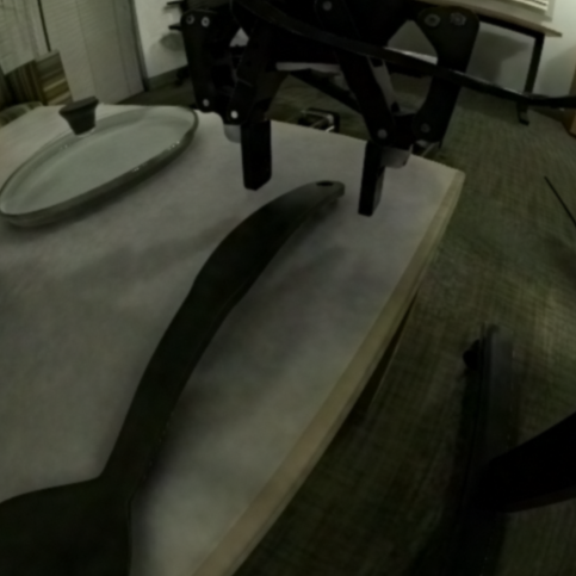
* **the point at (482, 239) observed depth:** 32.6 in
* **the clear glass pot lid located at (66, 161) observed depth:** 8.5 in
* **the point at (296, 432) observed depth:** 4.3 in
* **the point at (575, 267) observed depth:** 28.9 in
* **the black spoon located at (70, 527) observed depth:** 3.1 in
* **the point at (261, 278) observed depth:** 6.3 in
